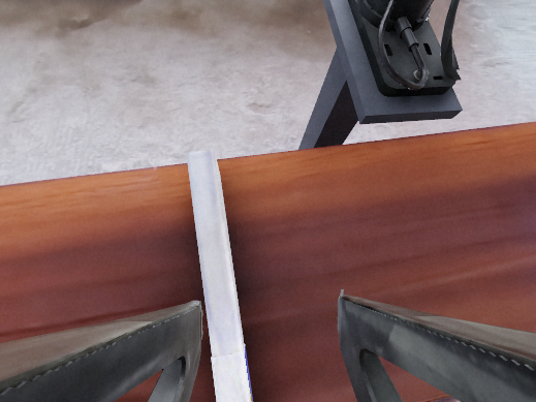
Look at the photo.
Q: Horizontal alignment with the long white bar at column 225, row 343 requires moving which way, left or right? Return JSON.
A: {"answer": "left"}
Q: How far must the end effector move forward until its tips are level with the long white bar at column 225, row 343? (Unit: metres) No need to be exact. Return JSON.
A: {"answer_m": 0.04}
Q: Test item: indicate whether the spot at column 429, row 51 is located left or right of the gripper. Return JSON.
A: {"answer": "right"}
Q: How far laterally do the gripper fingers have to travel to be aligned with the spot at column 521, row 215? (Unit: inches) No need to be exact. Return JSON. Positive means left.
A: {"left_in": -8}
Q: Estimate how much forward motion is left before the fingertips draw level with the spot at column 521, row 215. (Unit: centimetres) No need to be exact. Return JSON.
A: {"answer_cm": 11}
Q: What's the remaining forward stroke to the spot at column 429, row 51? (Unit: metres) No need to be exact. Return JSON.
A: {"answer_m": 0.17}
